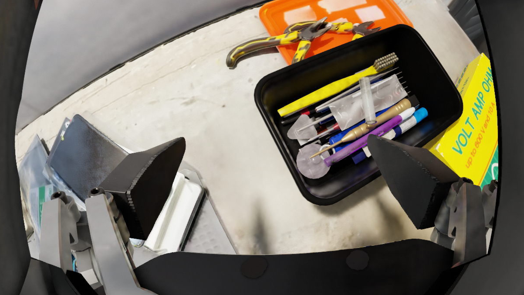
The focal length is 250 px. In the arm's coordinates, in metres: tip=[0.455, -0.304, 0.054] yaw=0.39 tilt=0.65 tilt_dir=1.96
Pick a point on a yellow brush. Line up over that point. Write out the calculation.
Yellow brush: pixel (304, 101)
Going straight down, the gripper lands at: (271, 165)
Error right in the picture: about 0.033 m
Error up in the picture: about 0.057 m
Picture right, in the arm's axes = (cos(yaw), sin(yaw)) = (cos(0.39), sin(0.39)) = (0.925, 0.380)
Picture up, in the arm's axes = (-sin(yaw), cos(yaw)) = (-0.380, 0.925)
Move = error right * picture right + error up * picture up = 0.033 * (0.925, 0.380) + 0.057 * (-0.380, 0.925) = (0.009, 0.065) m
Goal = tip + move = (0.455, -0.304) + (0.009, 0.065) = (0.464, -0.239) m
Distance to move = sqrt(0.009^2 + 0.065^2) = 0.066 m
Lined up before the move (within 0.02 m)? 0.066 >= 0.02, so no
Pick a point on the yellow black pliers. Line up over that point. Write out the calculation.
Yellow black pliers: pixel (295, 37)
Going straight down, the gripper lands at: (271, 165)
Error right in the picture: about 0.029 m
Error up in the picture: about 0.132 m
Picture right, in the arm's axes = (cos(yaw), sin(yaw)) = (cos(0.39), sin(0.39)) = (0.925, 0.380)
Picture up, in the arm's axes = (-sin(yaw), cos(yaw)) = (-0.380, 0.925)
Move = error right * picture right + error up * picture up = 0.029 * (0.925, 0.380) + 0.132 * (-0.380, 0.925) = (-0.023, 0.133) m
Goal = tip + move = (0.455, -0.304) + (-0.023, 0.133) = (0.432, -0.171) m
Distance to move = sqrt((-0.023)^2 + 0.133^2) = 0.135 m
Lined up before the move (within 0.02 m)? 0.135 >= 0.02, so no
